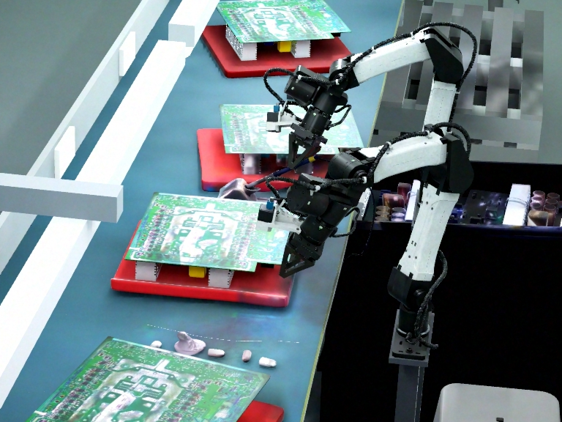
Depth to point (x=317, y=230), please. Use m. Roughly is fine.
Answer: around 3.4 m
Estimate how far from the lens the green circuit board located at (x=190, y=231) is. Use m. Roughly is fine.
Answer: around 3.8 m
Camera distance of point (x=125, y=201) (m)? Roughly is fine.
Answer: around 4.2 m
